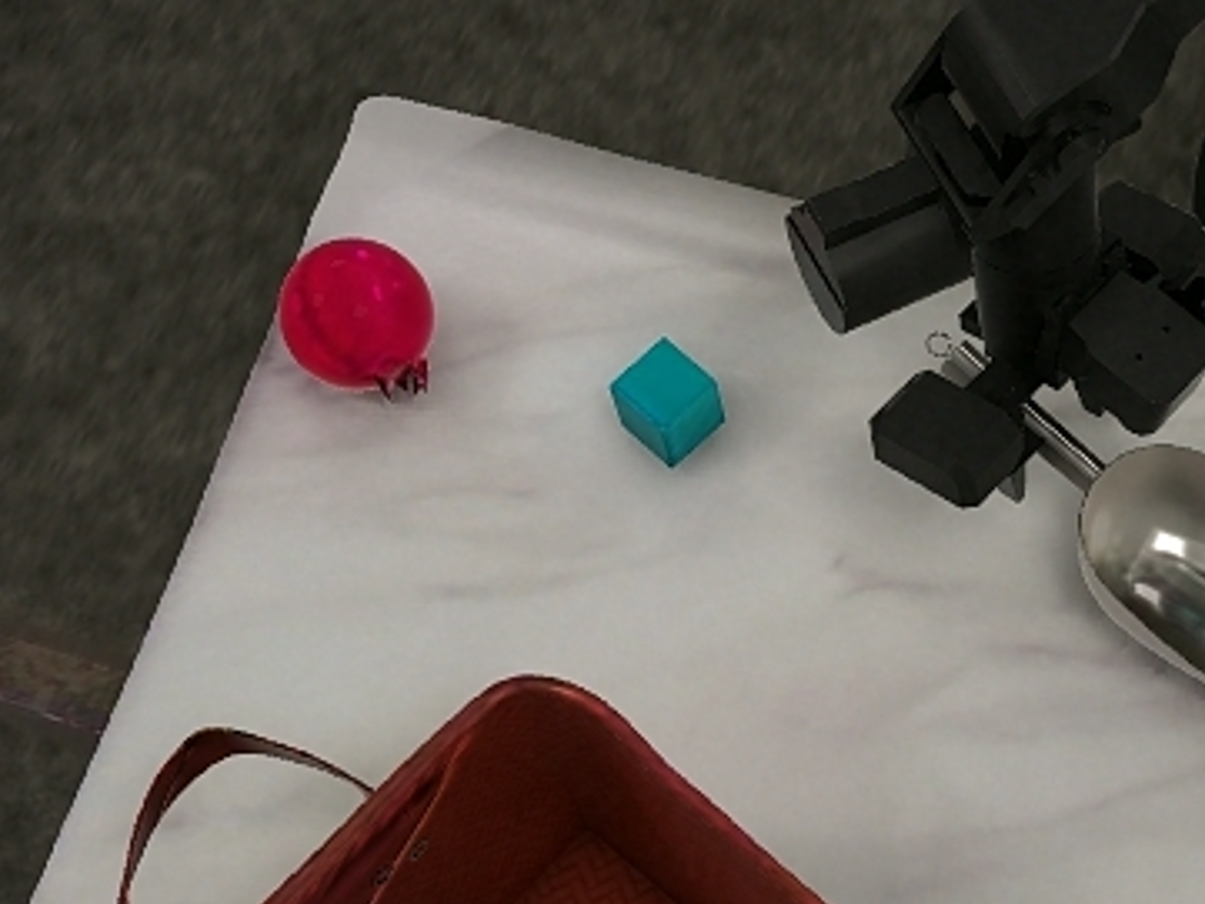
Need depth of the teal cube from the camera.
About 118.0 centimetres from the camera.
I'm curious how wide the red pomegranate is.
Looks like 7.9 centimetres.
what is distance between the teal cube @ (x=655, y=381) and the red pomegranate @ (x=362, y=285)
Roughly 15.6 centimetres.
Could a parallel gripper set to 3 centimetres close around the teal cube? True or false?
False
